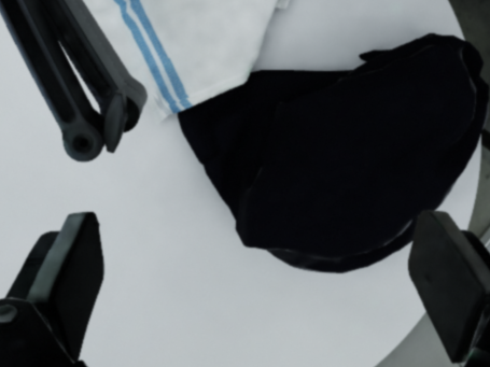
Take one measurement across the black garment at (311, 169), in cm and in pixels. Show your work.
True span ~ 29.4 cm
Edge pixels: (216, 190), (481, 132)
Span in pixels = sqrt((481 - 216)**2 + (190 - 132)**2) = 271 px
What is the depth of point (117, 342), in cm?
65.0
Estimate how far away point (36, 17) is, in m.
0.269
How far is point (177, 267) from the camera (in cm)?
60.8
